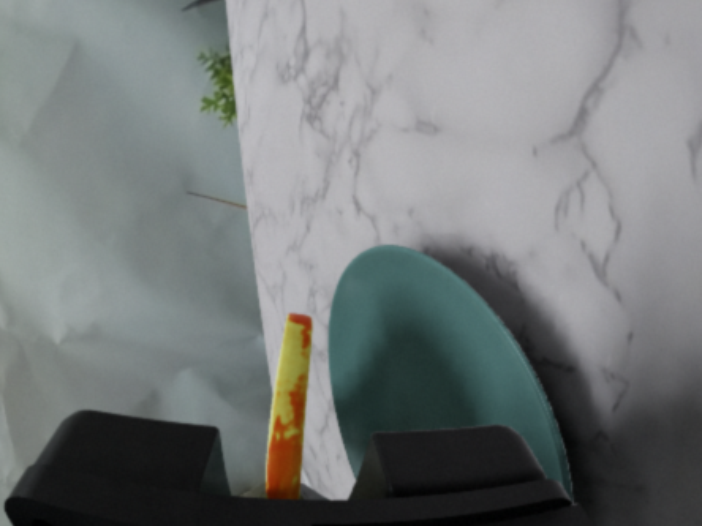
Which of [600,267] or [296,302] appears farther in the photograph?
[296,302]

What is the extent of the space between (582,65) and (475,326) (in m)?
0.09

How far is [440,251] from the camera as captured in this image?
17.8 cm

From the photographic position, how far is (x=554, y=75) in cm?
10.7

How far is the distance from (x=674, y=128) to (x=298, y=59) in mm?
247

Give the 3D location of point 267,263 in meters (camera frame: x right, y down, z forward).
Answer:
(-0.086, 0.000, 0.449)

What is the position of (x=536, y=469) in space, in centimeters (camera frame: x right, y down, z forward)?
(2.2, 2.4, 4.4)

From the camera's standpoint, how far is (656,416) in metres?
0.10

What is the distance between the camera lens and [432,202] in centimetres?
17.6

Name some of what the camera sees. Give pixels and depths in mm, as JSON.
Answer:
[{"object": "yellow toast slice", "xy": [296, 351], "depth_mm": 147}]

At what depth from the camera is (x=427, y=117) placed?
16.6cm

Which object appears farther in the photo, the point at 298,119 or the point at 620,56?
the point at 298,119

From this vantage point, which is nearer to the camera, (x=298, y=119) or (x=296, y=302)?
(x=298, y=119)

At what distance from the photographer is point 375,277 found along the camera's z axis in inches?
7.83

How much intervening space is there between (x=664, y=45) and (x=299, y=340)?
5.59 inches

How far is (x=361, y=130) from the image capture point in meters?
0.22

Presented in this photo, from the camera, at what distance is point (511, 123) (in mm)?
128

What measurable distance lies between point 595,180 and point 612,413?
0.07 meters
